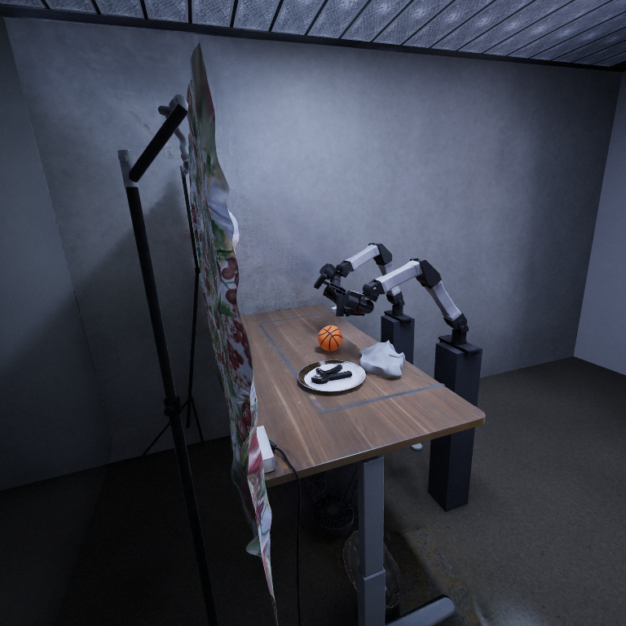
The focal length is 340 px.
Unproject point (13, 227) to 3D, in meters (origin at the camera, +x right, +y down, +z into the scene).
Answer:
(-1.534, -0.436, 1.740)

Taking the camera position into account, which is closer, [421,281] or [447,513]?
[421,281]

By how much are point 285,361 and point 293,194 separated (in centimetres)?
116.2

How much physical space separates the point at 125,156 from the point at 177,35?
69.23 inches

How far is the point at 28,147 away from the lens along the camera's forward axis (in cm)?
168.0

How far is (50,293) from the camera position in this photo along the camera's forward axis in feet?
6.119

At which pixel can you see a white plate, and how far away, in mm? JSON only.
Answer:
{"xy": [344, 384], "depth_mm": 1261}

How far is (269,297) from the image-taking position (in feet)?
7.414

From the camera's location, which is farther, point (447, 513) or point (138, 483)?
point (138, 483)

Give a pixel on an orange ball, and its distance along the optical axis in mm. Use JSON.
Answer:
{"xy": [333, 337], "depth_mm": 1521}

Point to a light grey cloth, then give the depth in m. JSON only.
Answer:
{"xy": [387, 356], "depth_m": 1.342}

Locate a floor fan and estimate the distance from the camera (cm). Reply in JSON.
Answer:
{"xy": [332, 510], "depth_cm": 166.4}

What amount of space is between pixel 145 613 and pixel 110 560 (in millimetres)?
353

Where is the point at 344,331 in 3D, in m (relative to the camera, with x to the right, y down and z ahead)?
(0.169, 0.099, 1.825)

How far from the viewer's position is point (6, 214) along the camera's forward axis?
1718mm

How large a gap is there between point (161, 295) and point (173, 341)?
30.3 centimetres

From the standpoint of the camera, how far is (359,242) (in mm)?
2359

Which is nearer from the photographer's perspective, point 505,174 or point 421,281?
point 421,281

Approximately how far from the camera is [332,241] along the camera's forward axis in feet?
7.539

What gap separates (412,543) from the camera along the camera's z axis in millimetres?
1574

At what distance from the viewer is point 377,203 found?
233.0 centimetres

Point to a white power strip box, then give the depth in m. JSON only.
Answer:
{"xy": [266, 452], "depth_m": 0.856}
